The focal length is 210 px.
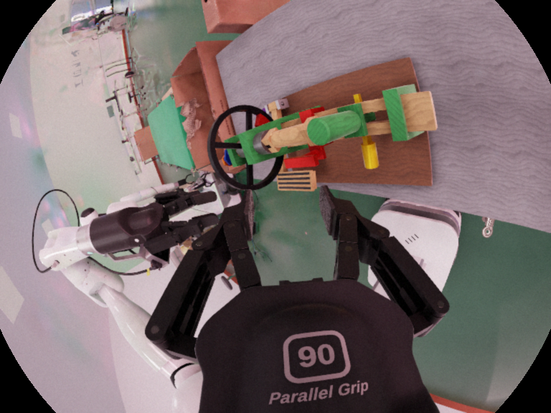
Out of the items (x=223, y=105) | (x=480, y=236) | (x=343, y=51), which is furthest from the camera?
(x=480, y=236)

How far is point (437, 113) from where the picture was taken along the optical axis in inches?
7.51

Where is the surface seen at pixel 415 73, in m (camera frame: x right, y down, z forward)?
(0.176, -0.167, 0.182)

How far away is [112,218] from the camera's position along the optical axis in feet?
0.910

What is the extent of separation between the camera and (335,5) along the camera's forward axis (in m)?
0.197

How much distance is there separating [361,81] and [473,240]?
1.205 metres

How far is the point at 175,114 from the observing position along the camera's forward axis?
4.228 feet

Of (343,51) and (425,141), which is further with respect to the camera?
(343,51)

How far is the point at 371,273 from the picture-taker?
3.795ft

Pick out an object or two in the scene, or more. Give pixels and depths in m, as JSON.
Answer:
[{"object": "green post", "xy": [356, 122], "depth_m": 0.167}, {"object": "flywheel", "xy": [259, 120], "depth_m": 0.267}, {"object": "machine bed", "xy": [412, 108], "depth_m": 0.136}, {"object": "yellow peg", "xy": [371, 154], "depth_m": 0.206}]

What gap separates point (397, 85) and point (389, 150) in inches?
3.75

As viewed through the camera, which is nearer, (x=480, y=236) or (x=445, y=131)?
(x=445, y=131)

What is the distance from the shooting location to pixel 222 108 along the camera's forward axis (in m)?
0.519

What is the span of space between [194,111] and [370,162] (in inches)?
29.35

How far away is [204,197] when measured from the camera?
340 millimetres

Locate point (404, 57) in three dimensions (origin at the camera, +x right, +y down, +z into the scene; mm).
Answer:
(167, -193, 184)

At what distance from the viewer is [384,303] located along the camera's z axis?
0.064 meters

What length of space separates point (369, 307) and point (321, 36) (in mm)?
358
